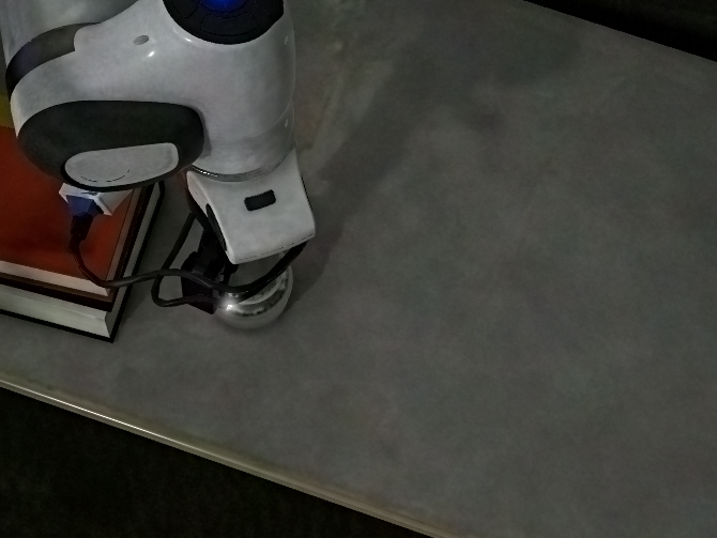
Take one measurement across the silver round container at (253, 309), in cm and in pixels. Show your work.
Real size: about 6.7 cm
Edges: (228, 324), (292, 287)
Size in pixels = sqrt((292 - 228)^2 + (324 - 287)^2) = 74 px
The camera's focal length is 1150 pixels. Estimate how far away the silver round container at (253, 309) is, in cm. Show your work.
Distance = focal length * real size / size in pixels = 1150 * 6.7 / 74 = 104.1 cm
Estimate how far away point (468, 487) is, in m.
1.008
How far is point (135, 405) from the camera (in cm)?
101.9
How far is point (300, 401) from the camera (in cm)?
102.6
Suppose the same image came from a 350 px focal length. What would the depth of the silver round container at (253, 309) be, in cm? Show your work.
Distance = focal length * real size / size in pixels = 350 * 6.7 / 74 = 31.7 cm
